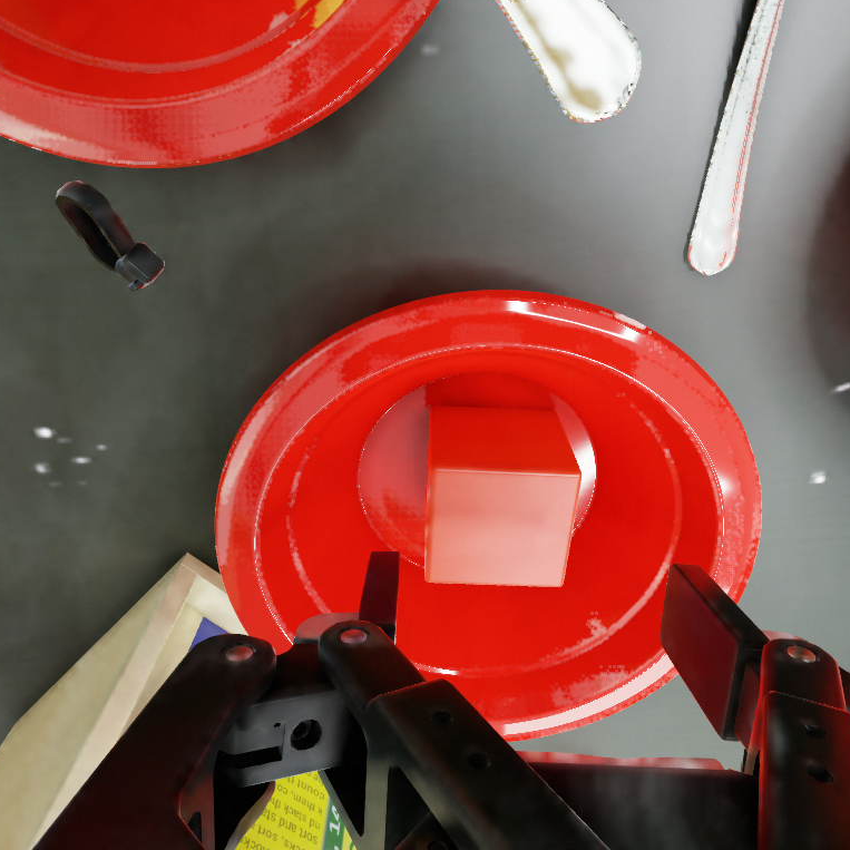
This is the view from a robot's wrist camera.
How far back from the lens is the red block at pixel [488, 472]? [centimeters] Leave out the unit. 20.3
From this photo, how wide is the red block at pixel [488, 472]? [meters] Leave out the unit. 0.048
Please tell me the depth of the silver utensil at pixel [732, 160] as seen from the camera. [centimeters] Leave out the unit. 20.6
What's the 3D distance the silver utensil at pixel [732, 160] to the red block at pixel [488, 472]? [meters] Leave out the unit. 0.123
